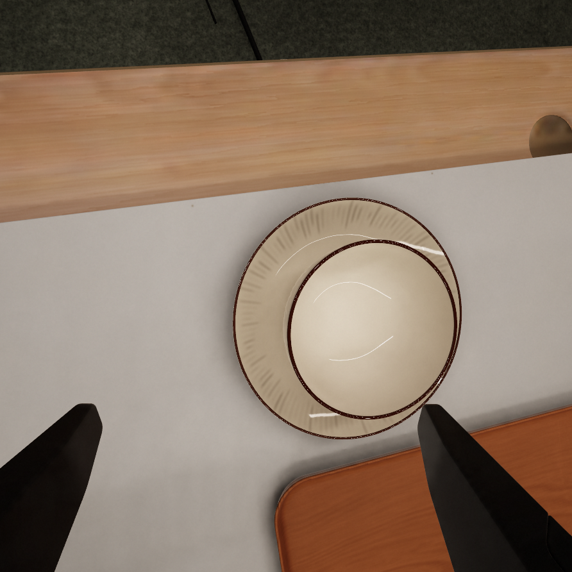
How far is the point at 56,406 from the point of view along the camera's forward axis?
0.290m

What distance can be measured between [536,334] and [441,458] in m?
0.344

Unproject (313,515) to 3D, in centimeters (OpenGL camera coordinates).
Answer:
(2.3, -18.8, -33.3)

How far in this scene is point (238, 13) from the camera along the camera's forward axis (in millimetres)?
917

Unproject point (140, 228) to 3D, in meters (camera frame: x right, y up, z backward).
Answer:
(-0.105, 0.041, -0.297)

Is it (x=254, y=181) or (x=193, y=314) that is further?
(x=254, y=181)

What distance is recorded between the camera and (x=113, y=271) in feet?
0.965

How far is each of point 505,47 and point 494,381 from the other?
108.7 centimetres

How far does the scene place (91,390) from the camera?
0.968 ft

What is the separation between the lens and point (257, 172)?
33.4 centimetres

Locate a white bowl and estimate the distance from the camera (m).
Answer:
[339, 350], 0.316 m

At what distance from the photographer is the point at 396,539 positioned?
351 mm

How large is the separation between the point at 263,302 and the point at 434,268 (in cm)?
12.2

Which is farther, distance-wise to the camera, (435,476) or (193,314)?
(193,314)

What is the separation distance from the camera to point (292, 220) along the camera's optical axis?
0.292 meters

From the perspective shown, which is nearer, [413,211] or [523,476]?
[413,211]

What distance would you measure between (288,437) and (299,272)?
133 mm

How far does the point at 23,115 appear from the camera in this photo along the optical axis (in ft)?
0.969
